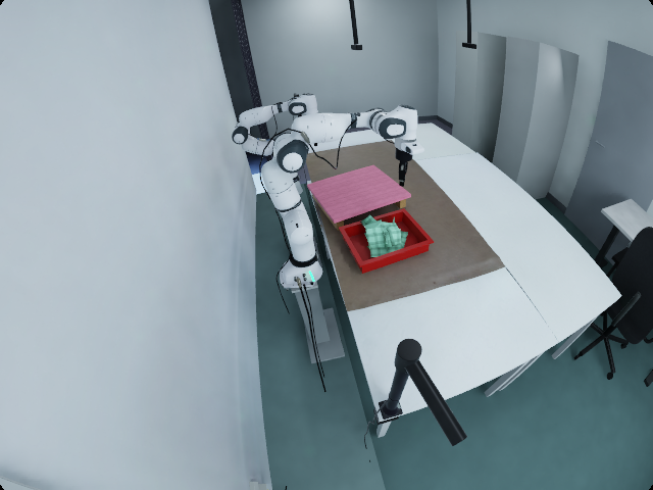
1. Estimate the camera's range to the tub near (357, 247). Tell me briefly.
1.38m, roughly.
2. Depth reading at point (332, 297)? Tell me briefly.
Around 2.10m.
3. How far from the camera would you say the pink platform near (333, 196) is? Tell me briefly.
1.58m.
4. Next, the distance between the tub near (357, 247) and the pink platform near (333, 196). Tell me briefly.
~0.37m
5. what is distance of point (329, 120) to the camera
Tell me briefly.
The camera is 0.90m from point (329, 120).
